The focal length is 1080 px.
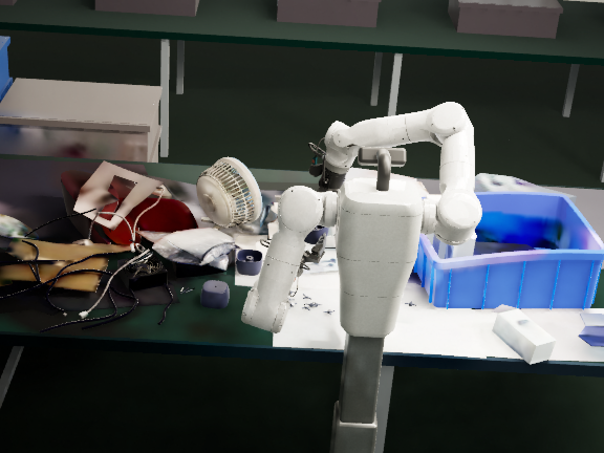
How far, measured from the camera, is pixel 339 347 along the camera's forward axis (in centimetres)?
320.5

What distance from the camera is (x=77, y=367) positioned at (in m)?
4.27

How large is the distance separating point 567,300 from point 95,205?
157.8 cm

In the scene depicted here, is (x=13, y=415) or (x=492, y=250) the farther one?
(x=13, y=415)

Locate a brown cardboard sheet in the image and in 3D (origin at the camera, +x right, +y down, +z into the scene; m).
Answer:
[21,273], at (-0.866, 0.144, 3.338)

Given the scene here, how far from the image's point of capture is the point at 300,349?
3.19 metres

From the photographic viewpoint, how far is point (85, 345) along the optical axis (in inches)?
124.80

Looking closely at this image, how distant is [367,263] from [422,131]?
17.20 inches

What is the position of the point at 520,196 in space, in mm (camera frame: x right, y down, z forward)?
(748, -102, 3726)

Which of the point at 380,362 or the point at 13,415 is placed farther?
the point at 13,415

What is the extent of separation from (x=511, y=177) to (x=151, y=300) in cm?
152.1

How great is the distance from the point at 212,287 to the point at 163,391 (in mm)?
972

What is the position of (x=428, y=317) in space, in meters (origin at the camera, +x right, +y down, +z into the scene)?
(0.394, 0.283, 3.388)

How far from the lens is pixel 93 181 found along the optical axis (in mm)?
3708

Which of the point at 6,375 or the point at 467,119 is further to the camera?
the point at 6,375

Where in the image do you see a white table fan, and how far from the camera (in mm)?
(209, 189), 3694 mm

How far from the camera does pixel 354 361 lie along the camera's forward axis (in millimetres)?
2988

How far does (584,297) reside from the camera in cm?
346.9

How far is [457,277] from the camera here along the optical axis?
338.1 centimetres
